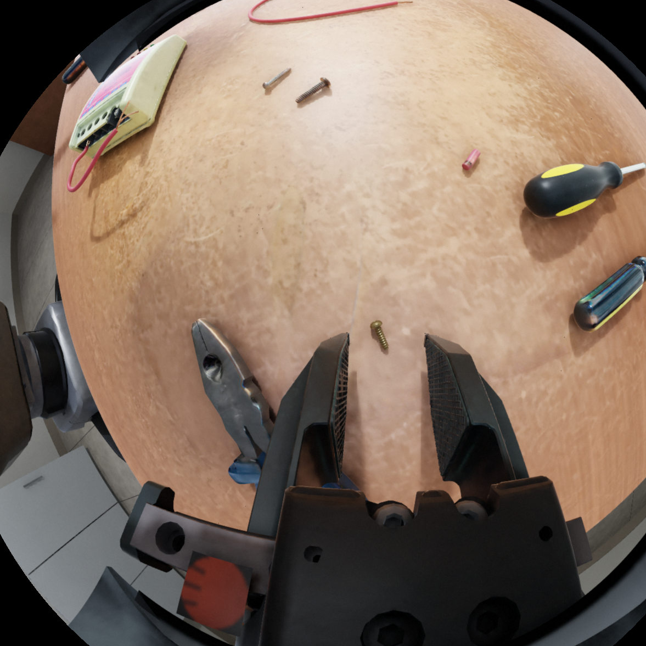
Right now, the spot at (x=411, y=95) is 13.7 centimeters from the gripper tips.
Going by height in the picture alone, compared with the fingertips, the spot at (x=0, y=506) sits lower.
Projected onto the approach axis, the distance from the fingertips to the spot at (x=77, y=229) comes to 5.7 centimeters.
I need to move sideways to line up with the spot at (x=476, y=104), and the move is 5.5 centimeters to the right.
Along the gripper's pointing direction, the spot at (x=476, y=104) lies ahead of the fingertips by 8.0 centimeters.
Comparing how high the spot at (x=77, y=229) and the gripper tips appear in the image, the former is higher.
